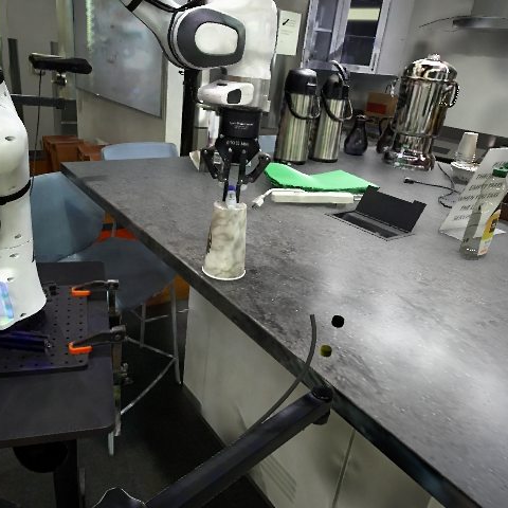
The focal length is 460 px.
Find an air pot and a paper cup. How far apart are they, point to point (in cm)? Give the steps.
Air pot: at (287, 150), depth ≈ 193.6 cm
Paper cup: at (217, 256), depth ≈ 91.4 cm
Offset in the image plane ≈ 53.8 cm
Depth offset = 193.6 - 91.4 = 102.2 cm
Straight-line distance = √(offset in the image plane² + depth offset²) = √(53.8² + 102.2²) = 115.5 cm
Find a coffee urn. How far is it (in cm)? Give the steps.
Location: (428, 124)
Edge pixels: (396, 105), (445, 118)
Size in pixels = √((445 - 396)² + (118 - 105)²) = 51 px
True size ≈ 21.4 cm
Distance = focal length · true size / size in pixels = 460 · 21.4 / 51 = 193.0 cm
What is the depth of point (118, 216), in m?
1.274
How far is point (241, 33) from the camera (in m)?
0.737
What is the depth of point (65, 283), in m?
1.106
